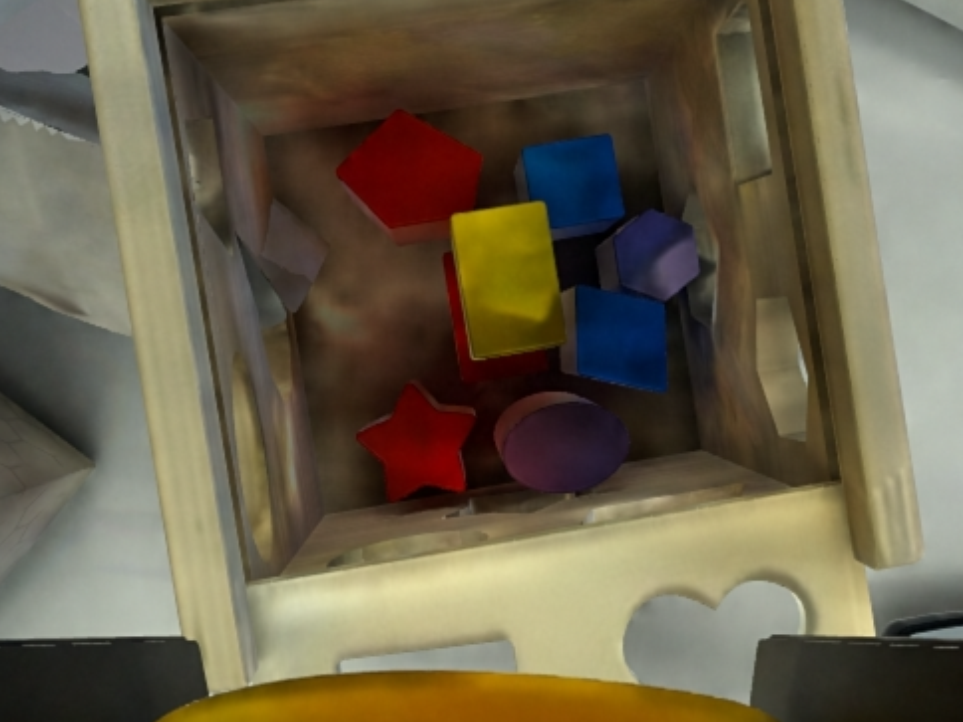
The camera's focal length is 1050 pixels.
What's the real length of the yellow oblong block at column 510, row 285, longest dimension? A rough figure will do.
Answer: 4 centimeters
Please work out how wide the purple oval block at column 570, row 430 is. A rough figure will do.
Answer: 4 centimeters
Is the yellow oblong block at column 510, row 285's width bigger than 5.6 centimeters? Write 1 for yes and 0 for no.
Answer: 0
